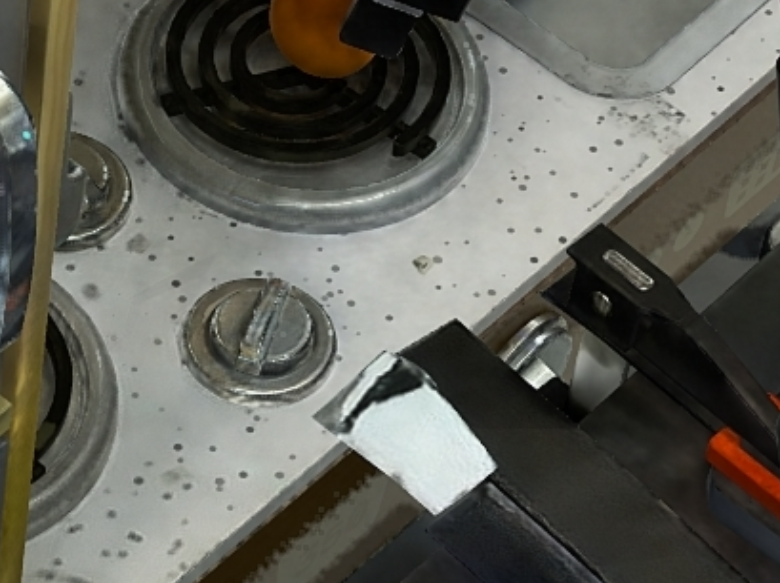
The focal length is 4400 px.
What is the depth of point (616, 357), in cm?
133.7
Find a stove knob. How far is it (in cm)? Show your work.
Pixel: (243, 341)
Edges: (217, 354), (306, 309)
Size in pixels = sqrt((306 - 217)^2 + (354 - 309)^2) = 100 px
Physical size ≈ 3.6 cm
Distance from the camera = focal length * physical size / size in pixels = 4400 * 3.6 / 100 = 158.4 cm
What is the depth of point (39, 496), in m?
1.446
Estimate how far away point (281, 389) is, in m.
1.496
